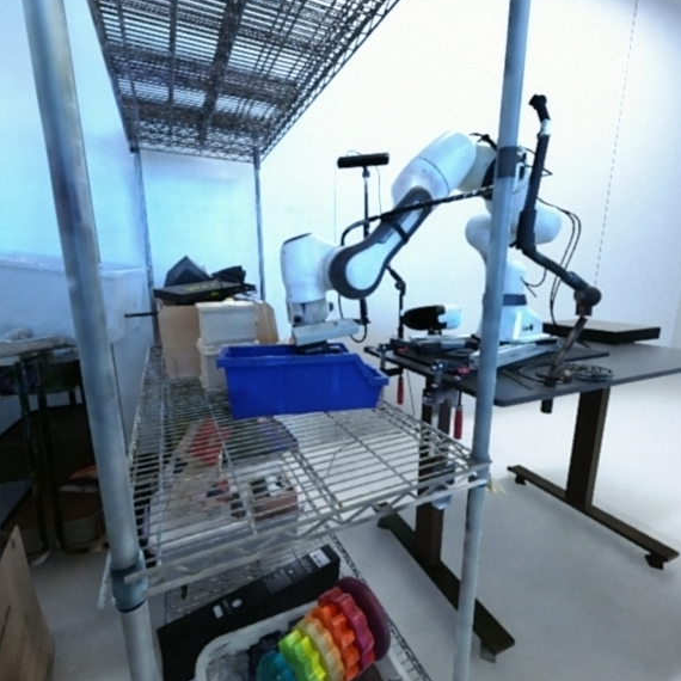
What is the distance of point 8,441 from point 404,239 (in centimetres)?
140.2

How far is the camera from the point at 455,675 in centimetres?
64.0

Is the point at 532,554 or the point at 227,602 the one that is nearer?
the point at 227,602

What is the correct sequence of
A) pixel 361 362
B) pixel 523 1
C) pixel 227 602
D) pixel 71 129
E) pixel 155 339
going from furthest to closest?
1. pixel 155 339
2. pixel 227 602
3. pixel 361 362
4. pixel 523 1
5. pixel 71 129

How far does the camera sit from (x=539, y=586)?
1.150 meters

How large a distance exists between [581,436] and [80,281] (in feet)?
5.619

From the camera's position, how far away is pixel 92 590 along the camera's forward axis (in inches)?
42.38

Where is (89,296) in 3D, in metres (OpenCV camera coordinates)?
(-0.213, -0.036, 0.281)

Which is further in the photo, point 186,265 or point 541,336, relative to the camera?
point 186,265

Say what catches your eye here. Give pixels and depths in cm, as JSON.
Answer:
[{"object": "blue bin", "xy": [314, 384], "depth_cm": 72.9}, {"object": "stacking gear", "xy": [267, 668], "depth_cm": 55.8}]

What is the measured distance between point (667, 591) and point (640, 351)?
0.772 metres

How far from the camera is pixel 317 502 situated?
5.064ft

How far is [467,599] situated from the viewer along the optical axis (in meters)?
0.603

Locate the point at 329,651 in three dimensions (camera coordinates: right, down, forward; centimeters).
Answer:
(-2.2, 55.1, 59.6)

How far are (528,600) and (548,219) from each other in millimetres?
1152

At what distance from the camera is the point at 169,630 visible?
0.713 metres

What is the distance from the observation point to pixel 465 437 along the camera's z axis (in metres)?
2.186

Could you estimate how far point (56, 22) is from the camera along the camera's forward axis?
0.817 feet
